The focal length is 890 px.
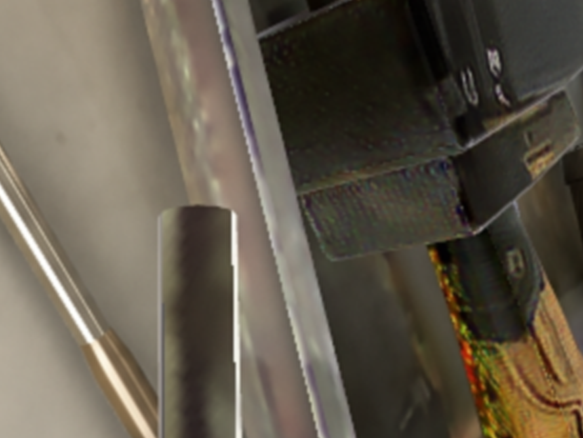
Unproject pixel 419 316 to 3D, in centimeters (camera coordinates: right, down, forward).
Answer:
(5.2, 4.0, 37.2)

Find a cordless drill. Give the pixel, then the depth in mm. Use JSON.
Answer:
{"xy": [367, 137], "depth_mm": 268}

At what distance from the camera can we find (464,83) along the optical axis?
0.855 ft

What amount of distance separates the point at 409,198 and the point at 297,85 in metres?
0.049

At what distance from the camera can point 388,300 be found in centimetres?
35.6

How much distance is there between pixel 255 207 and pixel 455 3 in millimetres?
84

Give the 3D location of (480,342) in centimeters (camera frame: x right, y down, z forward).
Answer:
(6.8, 4.5, 32.9)

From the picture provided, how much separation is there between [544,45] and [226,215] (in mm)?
239

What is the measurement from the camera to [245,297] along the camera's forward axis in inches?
10.22

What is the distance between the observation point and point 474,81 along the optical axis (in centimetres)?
26.6

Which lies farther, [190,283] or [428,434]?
[428,434]

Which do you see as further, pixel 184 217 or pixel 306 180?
pixel 306 180

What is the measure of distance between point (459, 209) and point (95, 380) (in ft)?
0.388

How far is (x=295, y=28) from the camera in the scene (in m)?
0.271

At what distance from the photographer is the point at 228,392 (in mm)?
98

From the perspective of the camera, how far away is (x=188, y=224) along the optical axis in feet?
0.332

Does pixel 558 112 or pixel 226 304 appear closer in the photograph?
pixel 226 304

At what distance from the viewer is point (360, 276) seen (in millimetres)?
344
